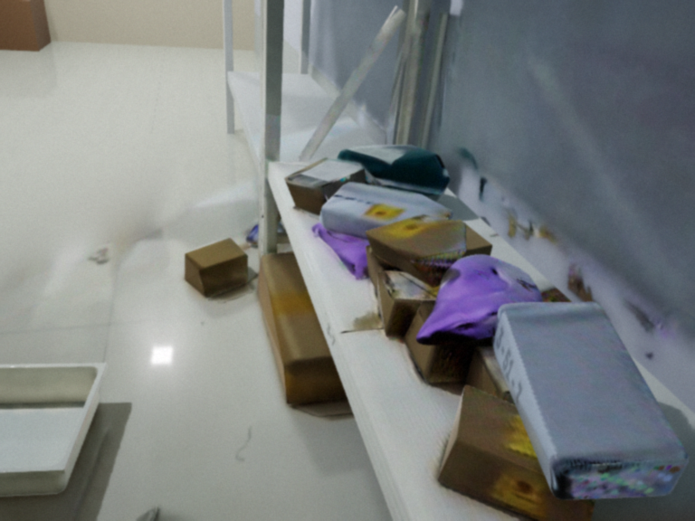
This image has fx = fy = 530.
Comparing the grey parcel at pixel <587, 449> and the purple bag parcel at pixel <489, 280>, the more distant object is the purple bag parcel.
The purple bag parcel at pixel <489, 280> and pixel <392, 193> sit about 36.4 centimeters from each other.
As the crow flies, the brown parcel at pixel <446, 240> to the grey parcel at pixel <587, 449> is 39.0 centimeters.
As the crow flies, pixel <404, 308> to pixel <506, 425> is 22.5 centimeters.
